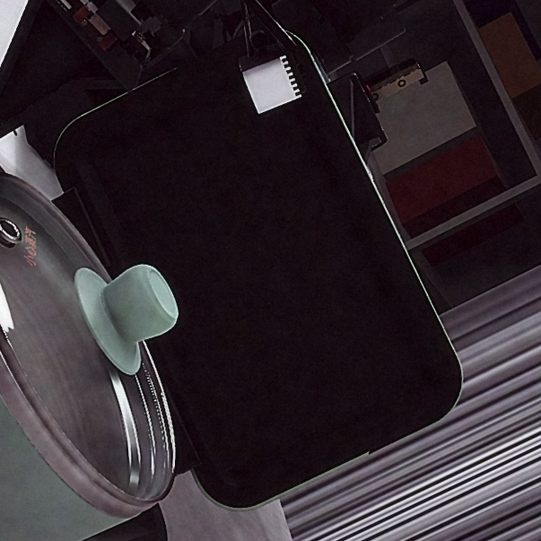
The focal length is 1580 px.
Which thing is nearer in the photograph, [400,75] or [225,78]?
[225,78]

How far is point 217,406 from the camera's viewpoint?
941 mm

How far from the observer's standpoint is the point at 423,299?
0.917 meters

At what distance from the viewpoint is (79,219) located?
3.118ft

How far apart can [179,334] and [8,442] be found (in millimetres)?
350

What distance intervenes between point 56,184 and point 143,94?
0.899 feet

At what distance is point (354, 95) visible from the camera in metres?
1.027

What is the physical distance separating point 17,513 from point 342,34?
0.275m

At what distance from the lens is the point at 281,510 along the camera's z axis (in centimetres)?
137.3

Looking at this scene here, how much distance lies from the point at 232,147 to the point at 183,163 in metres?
0.032

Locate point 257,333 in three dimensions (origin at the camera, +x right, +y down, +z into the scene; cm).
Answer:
(-0.7, 3.7, 94.1)

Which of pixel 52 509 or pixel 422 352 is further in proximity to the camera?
pixel 422 352

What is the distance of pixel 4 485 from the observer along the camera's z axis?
613mm

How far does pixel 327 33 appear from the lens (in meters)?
1.099

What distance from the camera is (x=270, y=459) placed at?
3.061 ft

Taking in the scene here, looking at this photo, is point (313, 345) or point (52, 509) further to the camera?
point (313, 345)

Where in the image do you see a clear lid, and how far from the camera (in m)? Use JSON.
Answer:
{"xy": [80, 341], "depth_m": 0.635}

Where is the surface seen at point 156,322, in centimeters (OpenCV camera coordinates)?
(-4.7, 2.2, 65.5)
